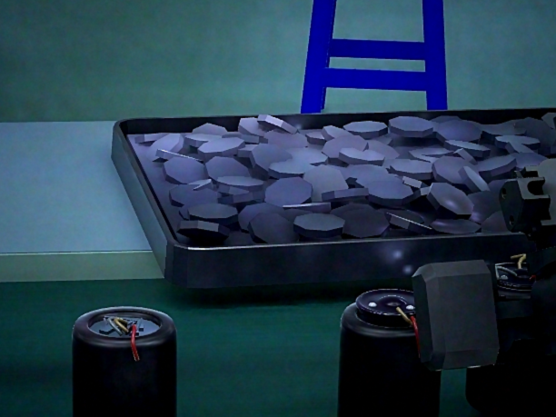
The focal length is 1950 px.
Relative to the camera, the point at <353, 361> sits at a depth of 1.19 metres.
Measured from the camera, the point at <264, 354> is 1.36 metres away.
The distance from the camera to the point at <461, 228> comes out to 1.49 metres.
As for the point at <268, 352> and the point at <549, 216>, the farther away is the point at <268, 352>.
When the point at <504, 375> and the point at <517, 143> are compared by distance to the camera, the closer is the point at <504, 375>.
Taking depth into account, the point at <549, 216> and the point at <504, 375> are 0.14 metres apart.
